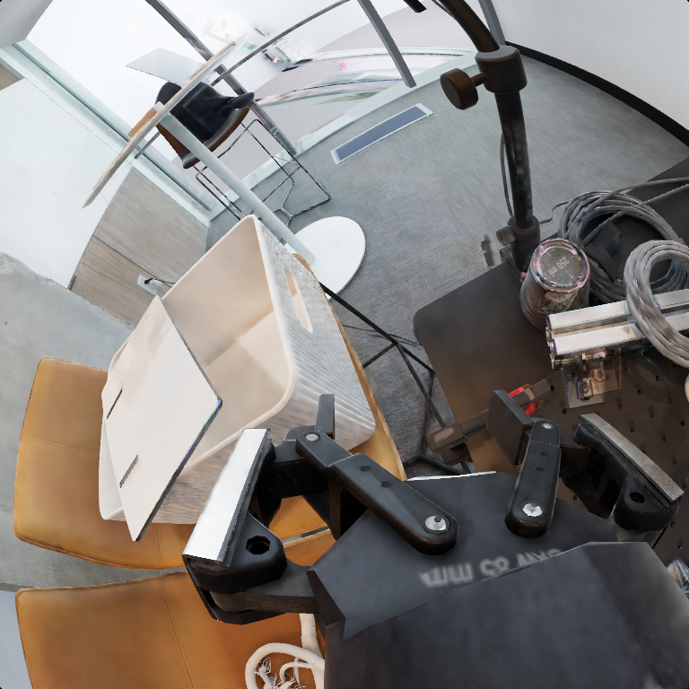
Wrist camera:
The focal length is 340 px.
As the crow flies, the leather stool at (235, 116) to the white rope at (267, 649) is 1959 millimetres.
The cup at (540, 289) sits 253 millimetres from the camera.
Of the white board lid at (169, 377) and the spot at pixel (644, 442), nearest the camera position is the spot at pixel (644, 442).
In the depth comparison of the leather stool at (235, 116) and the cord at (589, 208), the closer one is the cord.
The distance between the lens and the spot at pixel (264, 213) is 1377 millimetres.
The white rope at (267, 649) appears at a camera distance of 289 millimetres.
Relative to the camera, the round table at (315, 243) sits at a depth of 1731 millimetres.
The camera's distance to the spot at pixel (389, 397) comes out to 1175 millimetres.
